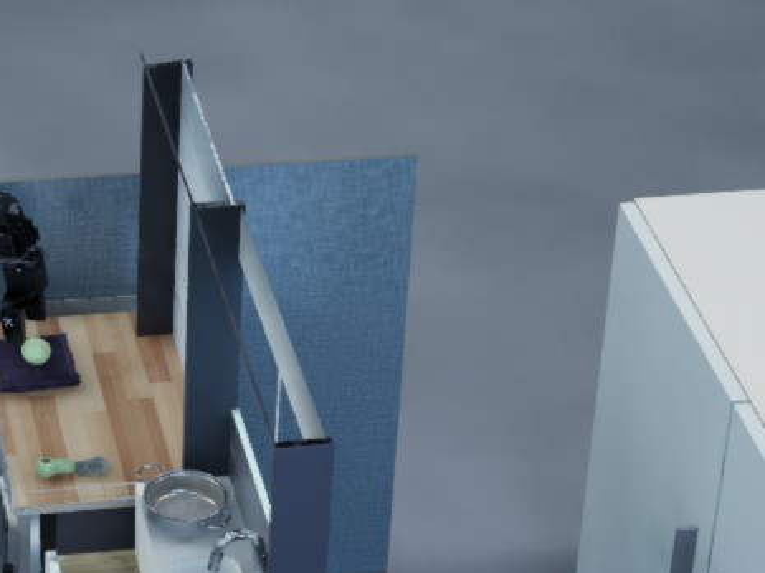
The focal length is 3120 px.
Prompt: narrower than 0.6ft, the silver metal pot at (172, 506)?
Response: Yes.

